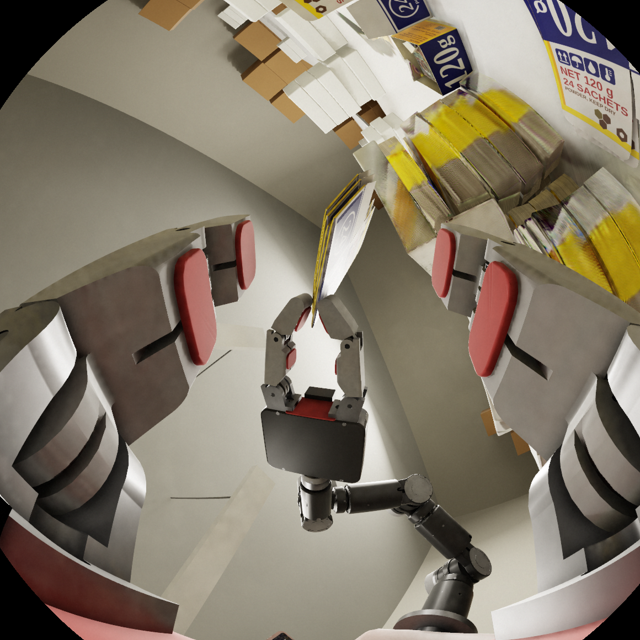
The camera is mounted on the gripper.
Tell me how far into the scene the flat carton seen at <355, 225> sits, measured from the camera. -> about 11.2 inches
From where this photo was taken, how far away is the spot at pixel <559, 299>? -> about 1.5 inches
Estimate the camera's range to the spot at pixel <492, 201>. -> about 9.4 inches
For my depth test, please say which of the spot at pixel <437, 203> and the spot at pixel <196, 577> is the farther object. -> the spot at pixel <196, 577>
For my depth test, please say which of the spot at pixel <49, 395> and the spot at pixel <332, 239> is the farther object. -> the spot at pixel <332, 239>
